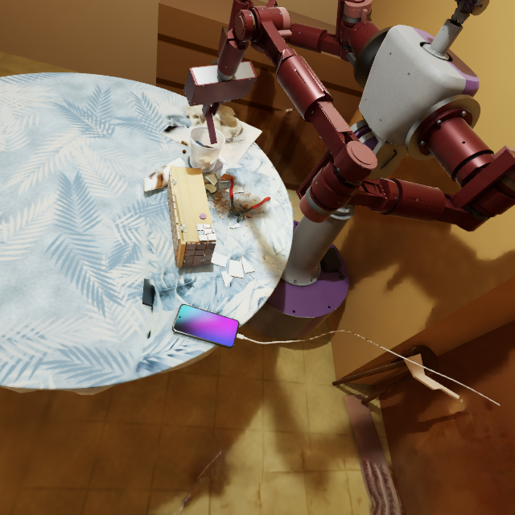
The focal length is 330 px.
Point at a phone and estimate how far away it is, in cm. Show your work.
Pixel: (220, 335)
Endpoints: (175, 317), (236, 335)
Apparent span = √((236 − 175)² + (335 − 317)²) = 64 px
Actual span ≈ 15.4 cm
Distance from the camera = focal length × actual span / apparent span = 330 × 15.4 / 64 = 79.4 cm
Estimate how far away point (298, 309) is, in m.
1.42
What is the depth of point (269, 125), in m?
1.94
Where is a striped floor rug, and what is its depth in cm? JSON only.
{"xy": [364, 430], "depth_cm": 148.9}
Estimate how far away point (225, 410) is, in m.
1.40
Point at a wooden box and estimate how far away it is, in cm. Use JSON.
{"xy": [195, 241], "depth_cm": 81.8}
